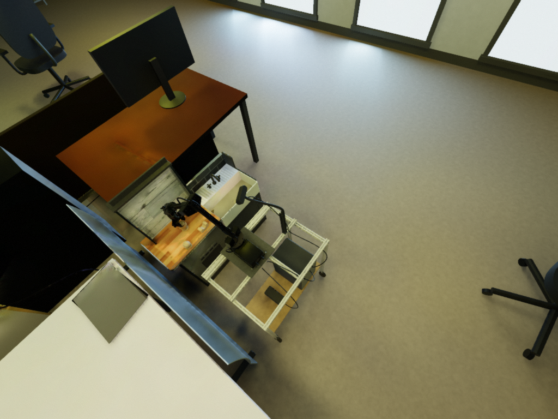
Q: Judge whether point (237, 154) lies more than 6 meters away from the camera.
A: No.
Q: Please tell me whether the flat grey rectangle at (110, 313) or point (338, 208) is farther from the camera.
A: point (338, 208)
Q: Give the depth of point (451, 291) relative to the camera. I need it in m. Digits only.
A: 1.70
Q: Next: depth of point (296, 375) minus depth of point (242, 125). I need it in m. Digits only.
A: -1.20
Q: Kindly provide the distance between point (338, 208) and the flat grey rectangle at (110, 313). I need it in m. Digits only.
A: 1.65
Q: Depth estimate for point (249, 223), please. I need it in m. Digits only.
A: 1.42
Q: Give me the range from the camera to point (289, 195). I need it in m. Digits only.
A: 2.21
